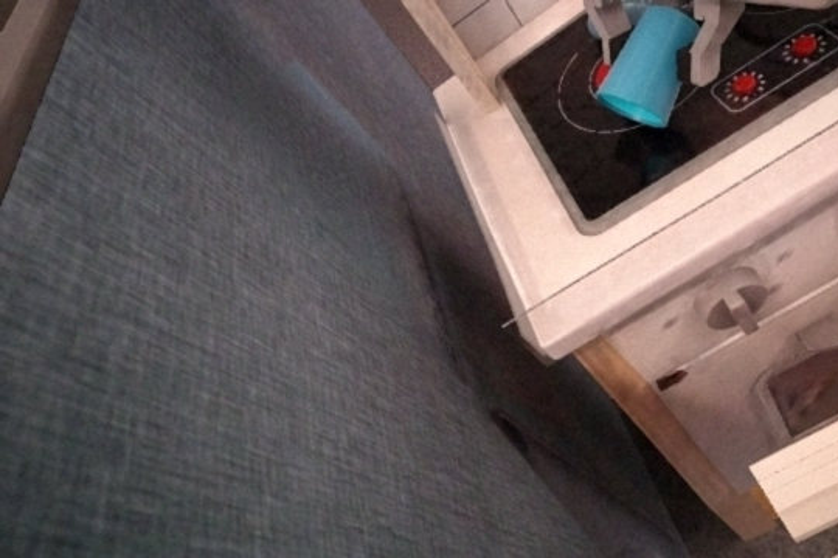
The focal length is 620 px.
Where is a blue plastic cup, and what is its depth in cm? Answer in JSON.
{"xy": [638, 93], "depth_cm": 31.9}
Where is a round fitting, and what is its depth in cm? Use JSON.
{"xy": [719, 298], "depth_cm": 34.7}
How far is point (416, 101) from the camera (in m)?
0.953
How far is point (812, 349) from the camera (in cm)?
41.2
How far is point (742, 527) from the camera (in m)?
0.756
